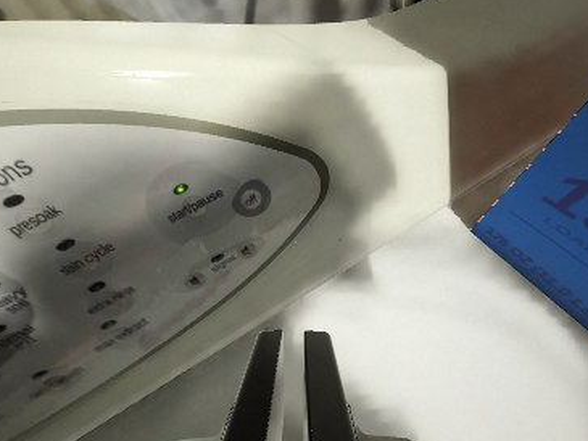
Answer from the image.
Can you measure the stain cycle button near (x=82, y=263) to the presoak button near (x=29, y=219)?
A) 0.9 inches B) 1.8 inches C) 3.6 inches D) 0.5 inches
-> A)
Depth-wise, which is further back, the spot at pixel (x=571, y=195) or the spot at pixel (x=453, y=218)?
A) the spot at pixel (x=571, y=195) B) the spot at pixel (x=453, y=218)
-> B)
For this image, determine the depth of the stain cycle button near (x=82, y=263).
A) 7.3 inches B) 4.1 inches
-> B)
Where along the depth axis is the presoak button near (x=29, y=219), counting from the camera?
A) 1.0 inches B) 3.6 inches C) 1.9 inches
-> B)
